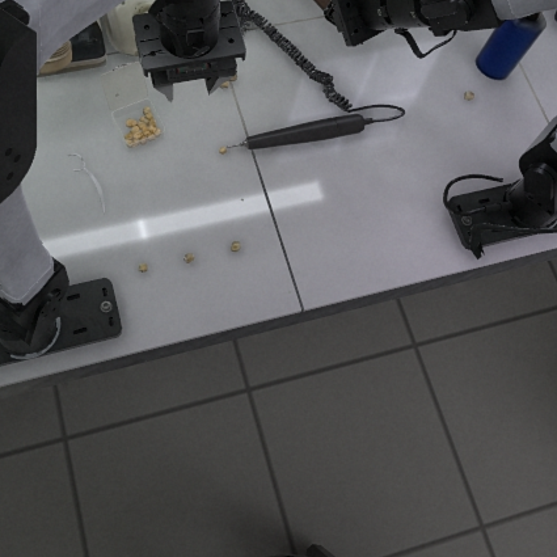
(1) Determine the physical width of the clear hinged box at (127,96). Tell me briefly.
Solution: That'd be about 0.053 metres.
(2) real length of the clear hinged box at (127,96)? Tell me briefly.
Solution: It's 0.100 metres long.
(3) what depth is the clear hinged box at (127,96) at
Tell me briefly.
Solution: 0.867 metres from the camera.
